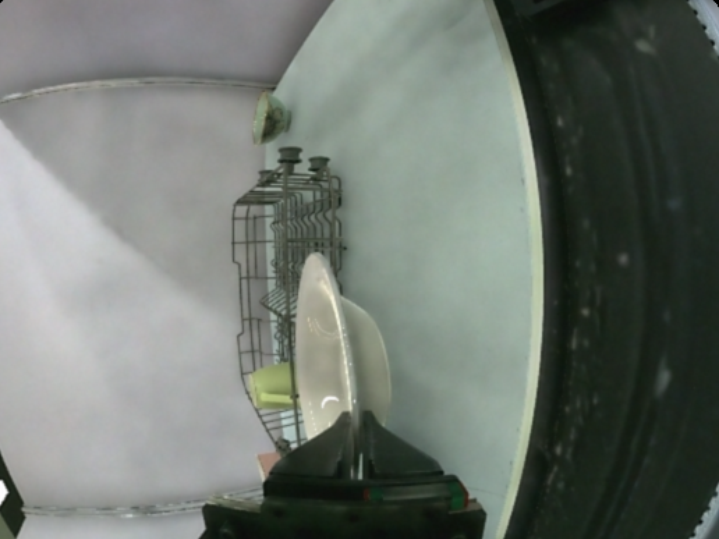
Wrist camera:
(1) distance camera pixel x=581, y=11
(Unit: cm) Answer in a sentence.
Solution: Pixel x=581, y=11 appears at a camera distance of 11.7 centimetres.
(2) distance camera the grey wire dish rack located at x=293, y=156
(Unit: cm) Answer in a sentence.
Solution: The grey wire dish rack located at x=293, y=156 appears at a camera distance of 33.7 centimetres.
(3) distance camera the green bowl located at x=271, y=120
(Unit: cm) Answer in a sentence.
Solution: The green bowl located at x=271, y=120 appears at a camera distance of 54.5 centimetres.
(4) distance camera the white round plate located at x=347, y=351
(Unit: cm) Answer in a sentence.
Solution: The white round plate located at x=347, y=351 appears at a camera distance of 13.9 centimetres.
